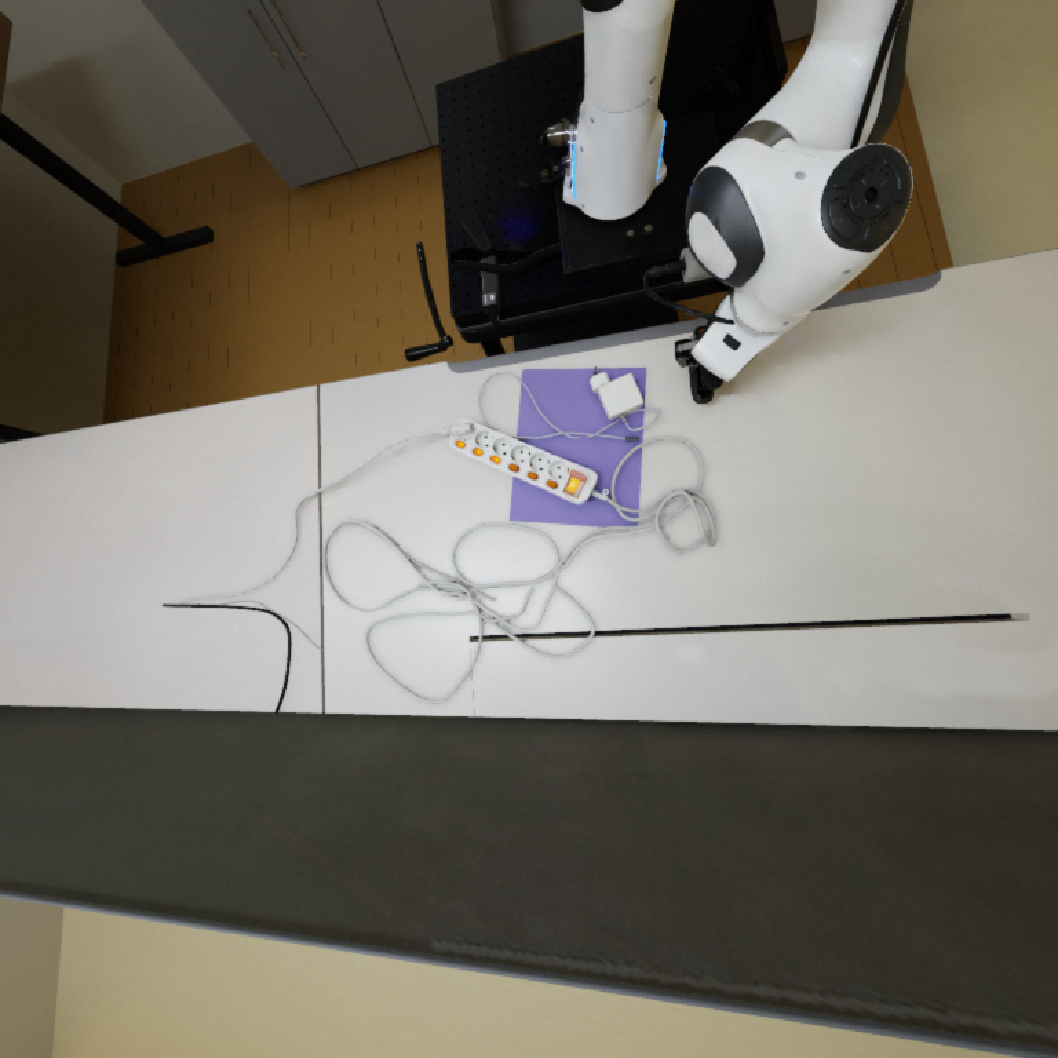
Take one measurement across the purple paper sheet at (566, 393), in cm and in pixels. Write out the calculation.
Physical span: about 13.7 cm
Endpoints: (566, 369), (568, 432)
Span in pixels = sqrt((568 - 566)^2 + (432 - 369)^2) = 63 px
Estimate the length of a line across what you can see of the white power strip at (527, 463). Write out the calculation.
Physical span: about 33.9 cm
Endpoints: (454, 433), (607, 496)
Span in pixels = sqrt((607 - 454)^2 + (496 - 433)^2) = 165 px
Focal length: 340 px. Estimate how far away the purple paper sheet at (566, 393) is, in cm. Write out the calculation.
Distance from the camera = focal length * physical span / span in pixels = 340 * 13.7 / 63 = 73.9 cm
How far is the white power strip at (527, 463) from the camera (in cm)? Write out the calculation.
Distance from the camera = focal length * physical span / span in pixels = 340 * 33.9 / 165 = 69.9 cm
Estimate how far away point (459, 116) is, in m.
0.748
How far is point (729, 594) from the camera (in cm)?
61.1
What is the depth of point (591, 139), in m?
0.534
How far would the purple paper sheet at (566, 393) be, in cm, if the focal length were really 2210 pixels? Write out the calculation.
Distance from the camera = focal length * physical span / span in pixels = 2210 * 13.7 / 63 = 480.6 cm
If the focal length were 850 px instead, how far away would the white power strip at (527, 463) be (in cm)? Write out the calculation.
Distance from the camera = focal length * physical span / span in pixels = 850 * 33.9 / 165 = 174.6 cm
